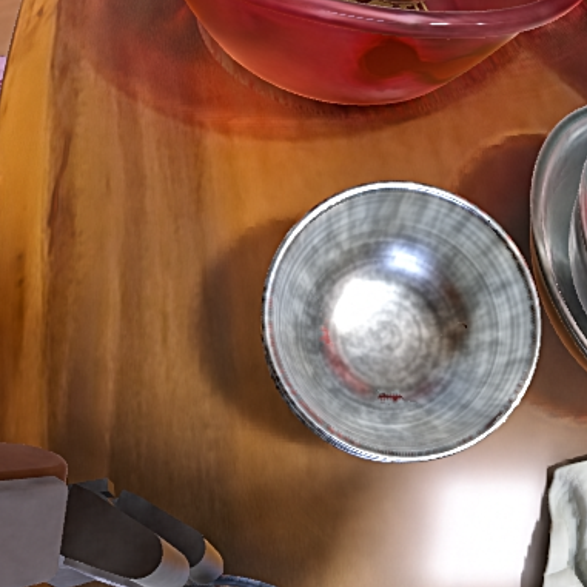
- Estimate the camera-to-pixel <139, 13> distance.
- 34.9 centimetres.
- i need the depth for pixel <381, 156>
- 31.9 centimetres.
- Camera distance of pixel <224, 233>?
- 29.8 centimetres.
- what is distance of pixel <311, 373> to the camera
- 23.7 centimetres.
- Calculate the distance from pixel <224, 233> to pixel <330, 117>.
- 10.3 centimetres.
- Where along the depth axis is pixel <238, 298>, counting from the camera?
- 28.7 centimetres.
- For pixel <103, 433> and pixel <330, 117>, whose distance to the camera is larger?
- Pixel <330, 117>.
